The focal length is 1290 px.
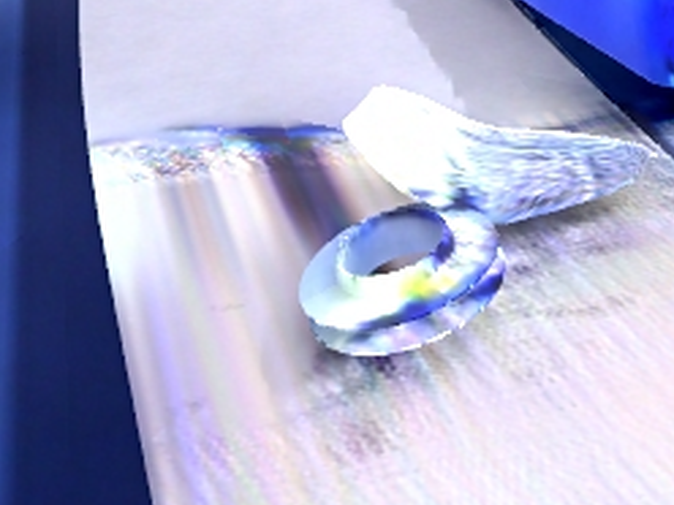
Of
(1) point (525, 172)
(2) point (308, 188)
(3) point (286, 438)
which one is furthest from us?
(2) point (308, 188)

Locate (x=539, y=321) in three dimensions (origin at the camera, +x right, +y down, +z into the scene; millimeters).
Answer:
(126, 43, 801)

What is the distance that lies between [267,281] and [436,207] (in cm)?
13.2

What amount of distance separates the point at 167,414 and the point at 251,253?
0.573ft

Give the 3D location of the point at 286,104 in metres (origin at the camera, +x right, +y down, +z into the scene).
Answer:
(-0.043, -0.128, 1.116)

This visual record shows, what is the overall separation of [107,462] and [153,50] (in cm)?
91.6

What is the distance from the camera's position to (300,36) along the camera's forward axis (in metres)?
1.245

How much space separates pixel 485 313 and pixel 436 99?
0.324 meters

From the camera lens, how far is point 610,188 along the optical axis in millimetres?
882

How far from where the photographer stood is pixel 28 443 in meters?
2.059

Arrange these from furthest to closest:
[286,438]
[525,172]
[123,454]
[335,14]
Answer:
[123,454] → [335,14] → [525,172] → [286,438]

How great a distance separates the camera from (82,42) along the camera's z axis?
129.4cm

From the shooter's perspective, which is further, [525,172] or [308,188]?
[308,188]

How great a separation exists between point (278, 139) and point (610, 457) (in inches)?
18.29

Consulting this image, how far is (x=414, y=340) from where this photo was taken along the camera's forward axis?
74.6cm

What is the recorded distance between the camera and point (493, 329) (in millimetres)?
800

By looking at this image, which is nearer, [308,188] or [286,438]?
[286,438]

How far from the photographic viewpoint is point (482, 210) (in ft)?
2.730

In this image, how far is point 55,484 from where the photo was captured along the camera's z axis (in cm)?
196.9

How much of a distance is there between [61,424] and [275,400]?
139.4 cm

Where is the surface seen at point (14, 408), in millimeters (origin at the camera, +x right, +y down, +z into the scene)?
(-517, 251, 2141)

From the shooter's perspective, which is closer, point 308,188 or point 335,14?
point 308,188

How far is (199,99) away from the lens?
1146mm
